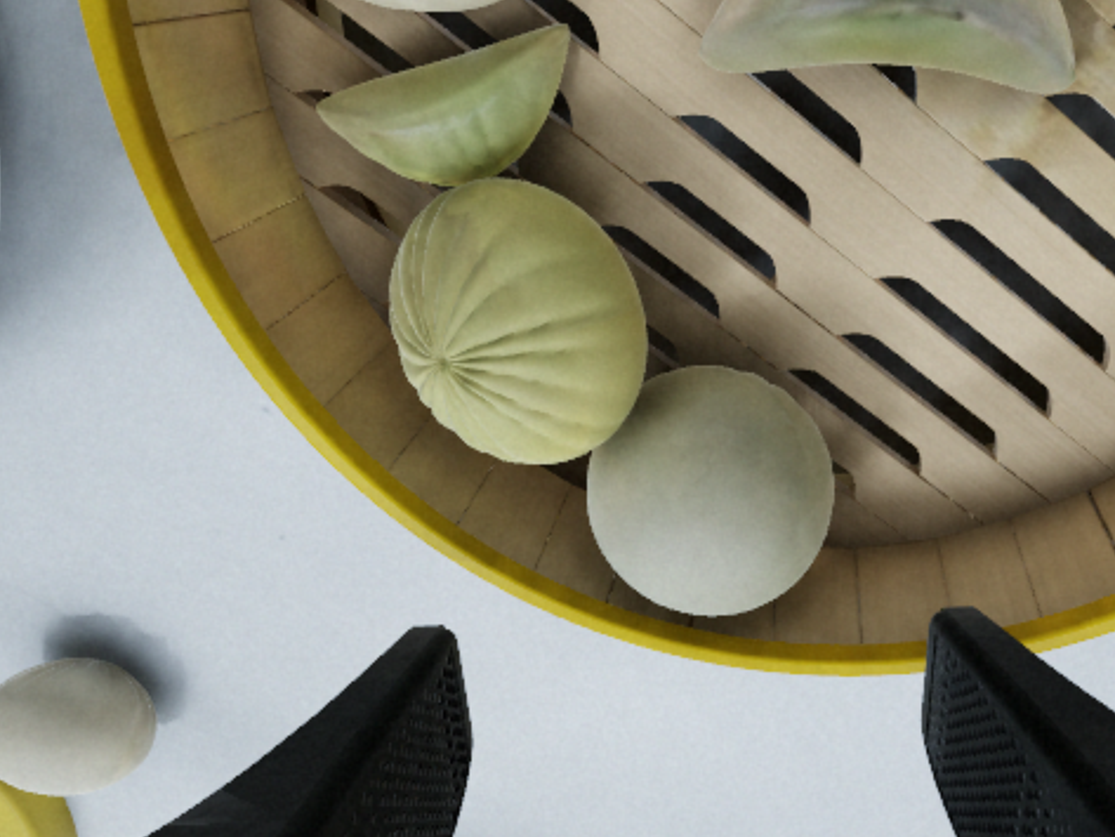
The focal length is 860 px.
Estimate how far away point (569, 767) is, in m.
0.301
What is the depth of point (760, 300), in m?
0.174
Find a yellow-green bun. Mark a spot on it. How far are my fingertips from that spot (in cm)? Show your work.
Where the fingertips would meet: pixel (694, 673), depth ≈ 11.8 cm
Yellow-green bun: pixel (538, 300), depth ≈ 14.1 cm
Forward = object depth − fingertip depth = 14.1 − 11.8 = 2.3 cm
Right of the fingertips ≈ -2.5 cm
Down from the fingertips ≈ -5.6 cm
Distance = √(forward² + right² + down²) = √(2.3² + (-2.5)² + (-5.6)²) = 6.5 cm
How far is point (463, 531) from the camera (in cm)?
17.0
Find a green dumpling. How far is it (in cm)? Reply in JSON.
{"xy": [441, 102], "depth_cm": 14.3}
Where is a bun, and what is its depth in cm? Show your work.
Location: (715, 517)
Opposite edges: (636, 590), (789, 394)
Size in the image = √((789 − 636)² + (590 − 394)²) = 249 px
Physical size ≈ 4.8 cm
Distance from the camera = focal length × physical size / size in the image = 860 × 4.8 / 249 = 16.6 cm
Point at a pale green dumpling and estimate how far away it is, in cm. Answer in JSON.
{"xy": [993, 17], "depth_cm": 12.0}
